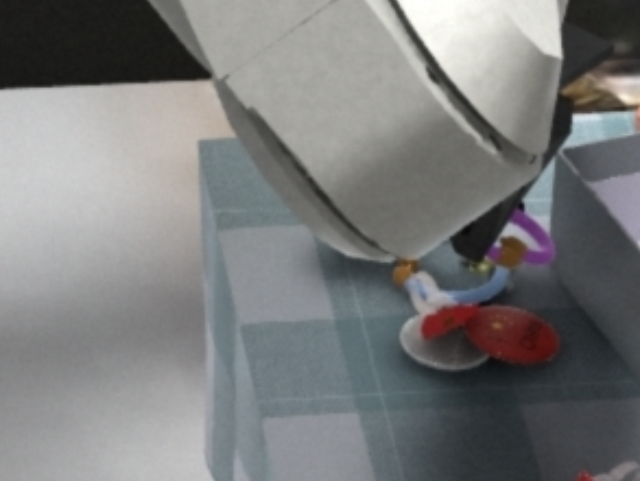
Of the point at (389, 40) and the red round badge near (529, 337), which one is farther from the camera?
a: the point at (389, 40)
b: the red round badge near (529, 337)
b: the red round badge near (529, 337)
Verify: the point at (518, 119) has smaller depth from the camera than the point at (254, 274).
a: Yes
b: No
a: Yes
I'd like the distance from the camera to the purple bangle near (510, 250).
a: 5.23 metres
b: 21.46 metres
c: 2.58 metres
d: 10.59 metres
c: 2.58 metres
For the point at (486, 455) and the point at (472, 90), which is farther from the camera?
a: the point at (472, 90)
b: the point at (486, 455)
b: the point at (486, 455)
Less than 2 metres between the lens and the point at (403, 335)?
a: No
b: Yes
a: No
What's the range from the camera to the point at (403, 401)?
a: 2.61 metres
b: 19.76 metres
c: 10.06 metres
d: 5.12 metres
a: 2.61 metres
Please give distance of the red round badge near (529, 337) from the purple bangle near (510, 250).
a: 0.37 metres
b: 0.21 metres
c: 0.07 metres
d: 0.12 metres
c: 0.07 metres
